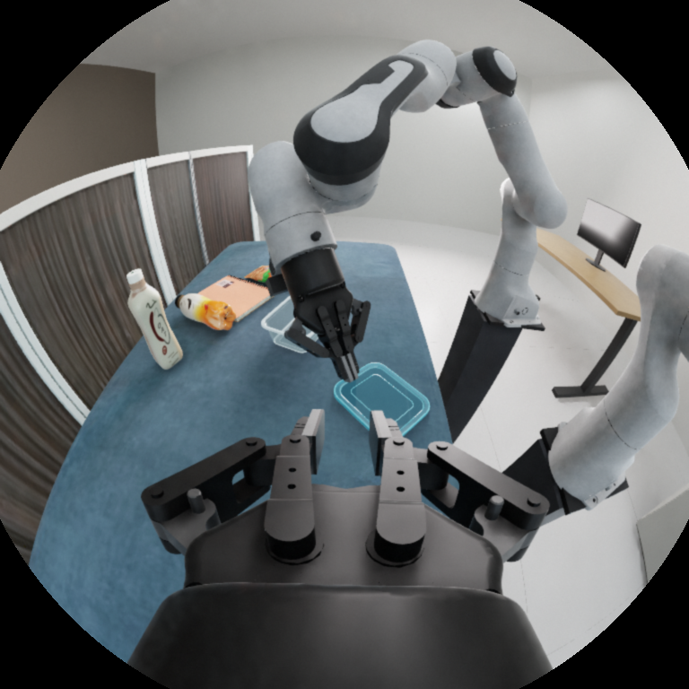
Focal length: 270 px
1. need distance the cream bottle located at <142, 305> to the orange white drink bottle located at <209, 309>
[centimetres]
Roughly 17.3 cm in a straight line.
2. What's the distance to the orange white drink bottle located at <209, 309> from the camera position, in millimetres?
Close to 535 mm.
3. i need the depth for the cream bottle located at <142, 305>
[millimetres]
Somewhere near 371 mm.
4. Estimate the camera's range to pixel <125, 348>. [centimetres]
I'd say 53.3 cm.
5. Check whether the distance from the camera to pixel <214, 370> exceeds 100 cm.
no
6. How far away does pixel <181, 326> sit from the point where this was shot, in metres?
0.586 m from the camera.
